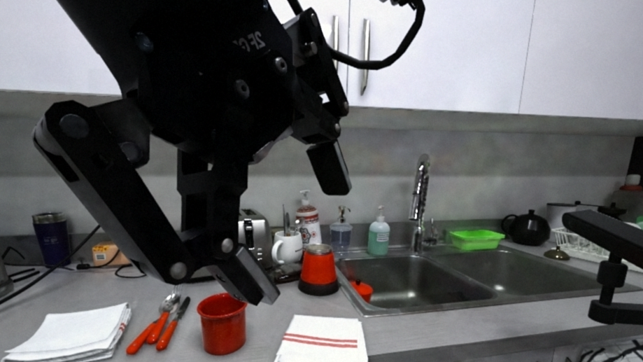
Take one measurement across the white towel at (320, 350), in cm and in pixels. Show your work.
Real span ≈ 15.8 cm
Edges: (282, 342), (367, 361)
Span in the image = √((367 − 282)² + (361 − 342)²) = 87 px
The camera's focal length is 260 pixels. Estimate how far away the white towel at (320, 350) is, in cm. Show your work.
Depth = focal length × real span / span in the image = 260 × 15.8 / 87 = 47.2 cm
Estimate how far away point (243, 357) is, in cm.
46.6
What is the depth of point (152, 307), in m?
0.64
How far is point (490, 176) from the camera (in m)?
1.22
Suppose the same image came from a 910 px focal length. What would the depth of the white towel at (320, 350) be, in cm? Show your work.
Depth = focal length × real span / span in the image = 910 × 15.8 / 87 = 165.3 cm
